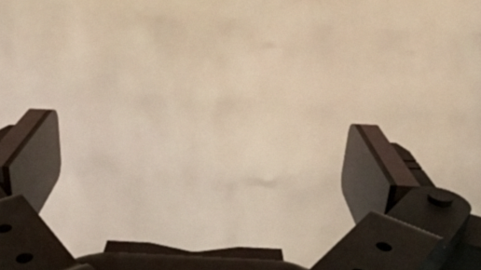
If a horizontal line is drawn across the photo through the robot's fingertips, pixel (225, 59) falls above it.
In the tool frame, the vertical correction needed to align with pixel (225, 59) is 6.0cm down.
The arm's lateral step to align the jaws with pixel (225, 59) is 1.1cm to the right.
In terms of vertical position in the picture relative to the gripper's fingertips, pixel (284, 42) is further up.
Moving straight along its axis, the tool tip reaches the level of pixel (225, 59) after 28.9cm.
